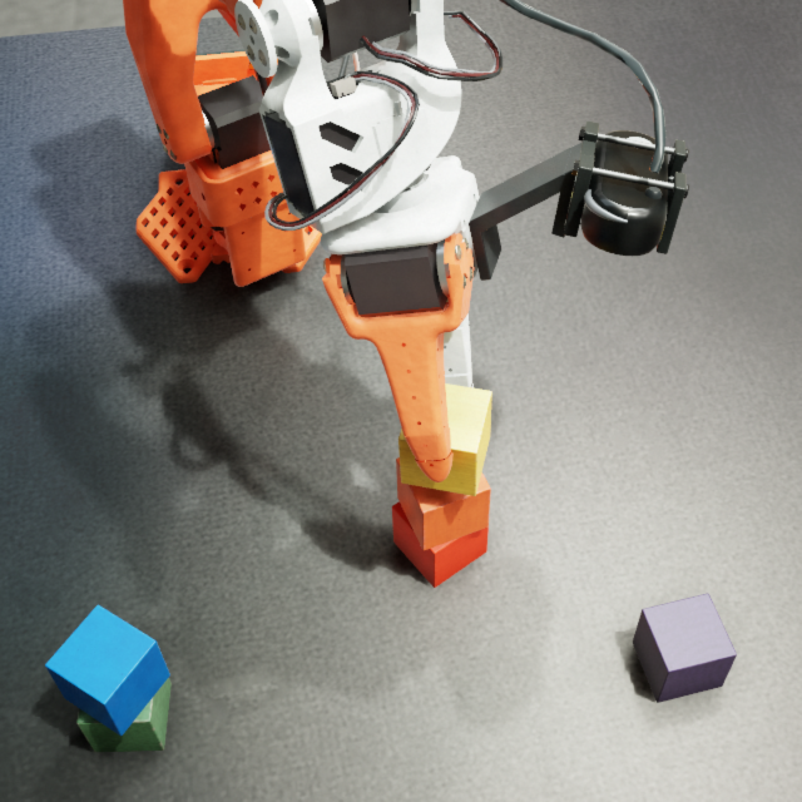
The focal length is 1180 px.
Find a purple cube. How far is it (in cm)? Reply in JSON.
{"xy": [666, 648], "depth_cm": 46.1}
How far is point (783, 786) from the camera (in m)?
0.457
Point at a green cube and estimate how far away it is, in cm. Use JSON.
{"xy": [147, 737], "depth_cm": 46.0}
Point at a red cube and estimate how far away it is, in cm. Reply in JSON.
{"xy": [447, 562], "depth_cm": 50.3}
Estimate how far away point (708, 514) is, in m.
0.533
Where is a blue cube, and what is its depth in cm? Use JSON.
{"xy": [109, 664], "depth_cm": 43.0}
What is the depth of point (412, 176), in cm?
39.1
